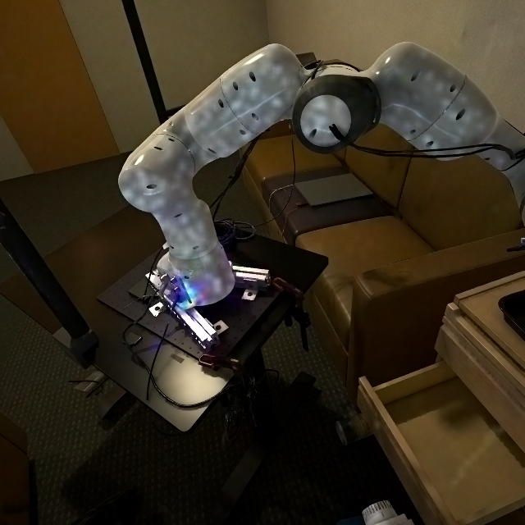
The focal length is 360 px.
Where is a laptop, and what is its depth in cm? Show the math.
Location: (321, 193)
Endpoints: (301, 195), (364, 184)
Apparent size = sqrt((364 - 301)**2 + (195 - 184)**2) = 64 px
Real size ~ 34.5 cm
Distance from the camera = focal length * real size / apparent size = 360 * 34.5 / 64 = 194.1 cm
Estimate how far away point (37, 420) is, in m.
1.602
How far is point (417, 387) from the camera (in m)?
1.038
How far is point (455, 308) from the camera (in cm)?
88.0
